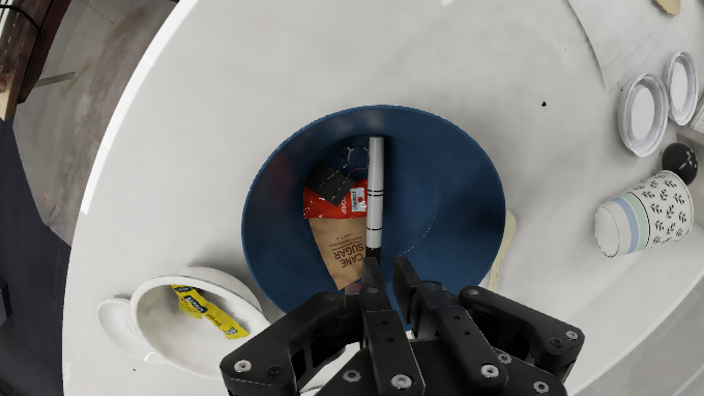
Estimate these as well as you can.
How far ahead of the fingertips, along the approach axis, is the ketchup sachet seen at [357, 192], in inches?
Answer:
about 2.8 inches
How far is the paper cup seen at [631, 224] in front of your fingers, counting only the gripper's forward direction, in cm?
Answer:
about 3.4 centimeters
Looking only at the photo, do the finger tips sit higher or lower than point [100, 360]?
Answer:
higher
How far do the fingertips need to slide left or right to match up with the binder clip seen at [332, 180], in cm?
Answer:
left: 2.9 centimeters
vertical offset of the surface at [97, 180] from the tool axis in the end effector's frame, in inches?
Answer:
up: 2.3 inches
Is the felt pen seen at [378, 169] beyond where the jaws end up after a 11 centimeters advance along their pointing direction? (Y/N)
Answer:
N
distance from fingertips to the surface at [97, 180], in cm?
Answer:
about 26.9 centimeters
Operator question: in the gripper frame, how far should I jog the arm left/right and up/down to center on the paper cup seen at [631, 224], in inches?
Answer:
right: 10.7 inches / up: 0.8 inches
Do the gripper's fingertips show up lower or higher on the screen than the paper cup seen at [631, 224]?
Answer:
lower
